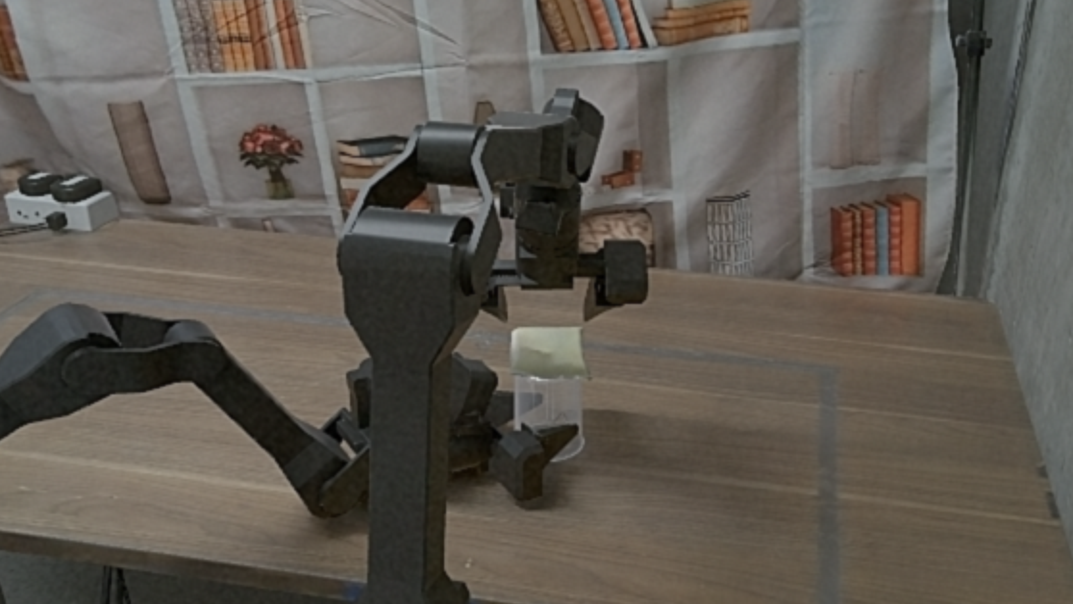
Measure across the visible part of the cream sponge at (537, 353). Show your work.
Real size ≈ 7.3 cm
Endpoints: (509, 353), (582, 353)
Size in the image = 582 − 509 = 73 px
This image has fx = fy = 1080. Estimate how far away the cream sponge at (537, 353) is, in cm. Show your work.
Depth = focal length × real size / size in the image = 1080 × 7.3 / 73 = 108.0 cm
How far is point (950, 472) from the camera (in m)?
1.121
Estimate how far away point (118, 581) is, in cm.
197.2
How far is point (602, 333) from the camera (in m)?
1.380
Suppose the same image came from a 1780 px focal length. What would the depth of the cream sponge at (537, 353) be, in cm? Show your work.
Depth = focal length × real size / size in the image = 1780 × 7.3 / 73 = 178.0 cm
